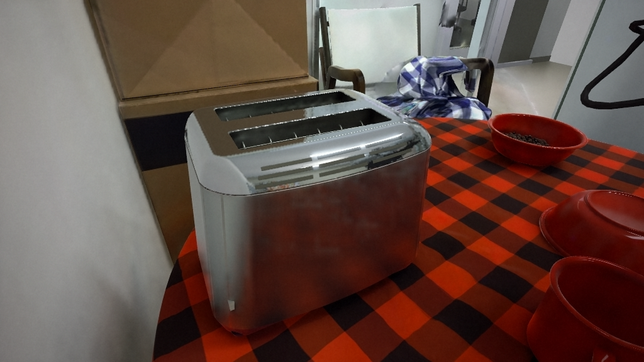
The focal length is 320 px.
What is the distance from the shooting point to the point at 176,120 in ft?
2.884

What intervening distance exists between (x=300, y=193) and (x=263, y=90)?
780 mm

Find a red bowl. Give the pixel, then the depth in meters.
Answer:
[555,134], 0.641 meters

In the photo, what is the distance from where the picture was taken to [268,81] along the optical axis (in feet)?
3.195

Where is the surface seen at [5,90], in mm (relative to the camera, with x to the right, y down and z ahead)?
(-292, -83, 297)

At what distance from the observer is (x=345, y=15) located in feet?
4.281

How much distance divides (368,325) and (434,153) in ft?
1.358

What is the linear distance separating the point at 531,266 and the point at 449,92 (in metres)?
1.026

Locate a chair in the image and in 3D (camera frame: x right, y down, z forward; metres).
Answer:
[375, 42], at (0.229, -0.592, 1.377)

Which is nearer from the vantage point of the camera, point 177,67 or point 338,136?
point 338,136

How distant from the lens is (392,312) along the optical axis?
33.5 cm

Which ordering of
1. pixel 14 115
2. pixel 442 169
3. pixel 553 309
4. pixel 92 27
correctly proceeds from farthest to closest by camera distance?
pixel 92 27 → pixel 442 169 → pixel 14 115 → pixel 553 309

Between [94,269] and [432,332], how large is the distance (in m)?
0.411

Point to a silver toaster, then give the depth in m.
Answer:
[266, 206], 0.230 m

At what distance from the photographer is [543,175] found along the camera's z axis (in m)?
0.572

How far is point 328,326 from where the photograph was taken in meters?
0.320

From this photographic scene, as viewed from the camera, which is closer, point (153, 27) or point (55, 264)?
point (55, 264)

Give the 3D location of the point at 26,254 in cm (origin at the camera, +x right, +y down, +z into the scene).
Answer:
(-24.6, 6.1, 26.9)

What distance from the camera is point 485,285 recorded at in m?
0.364

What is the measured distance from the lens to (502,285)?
36.4 cm
